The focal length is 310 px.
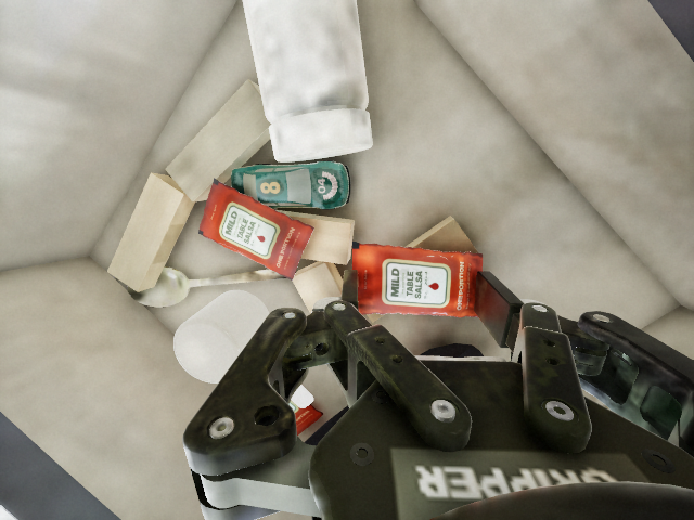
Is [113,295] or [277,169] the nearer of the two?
[277,169]

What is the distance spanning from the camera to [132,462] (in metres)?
0.17

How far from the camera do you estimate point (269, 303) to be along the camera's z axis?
0.706ft

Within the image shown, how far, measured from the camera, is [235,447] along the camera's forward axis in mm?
64

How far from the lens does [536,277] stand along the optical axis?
7.10 inches

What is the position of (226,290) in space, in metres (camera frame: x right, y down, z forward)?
(-0.086, 0.022, 0.218)

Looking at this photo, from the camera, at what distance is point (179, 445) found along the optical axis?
0.631 feet

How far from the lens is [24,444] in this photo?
148 millimetres

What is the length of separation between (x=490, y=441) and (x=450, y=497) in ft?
0.06

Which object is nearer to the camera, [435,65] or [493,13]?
[493,13]

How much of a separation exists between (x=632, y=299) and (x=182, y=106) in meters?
0.29

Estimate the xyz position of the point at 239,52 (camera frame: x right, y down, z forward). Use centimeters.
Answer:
(-6.1, -11.8, 17.3)

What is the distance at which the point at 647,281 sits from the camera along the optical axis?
0.17 meters

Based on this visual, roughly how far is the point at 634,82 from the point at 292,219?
145 mm

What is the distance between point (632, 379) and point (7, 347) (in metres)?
0.28

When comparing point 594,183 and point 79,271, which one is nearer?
point 594,183

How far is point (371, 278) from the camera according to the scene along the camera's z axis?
15.9cm
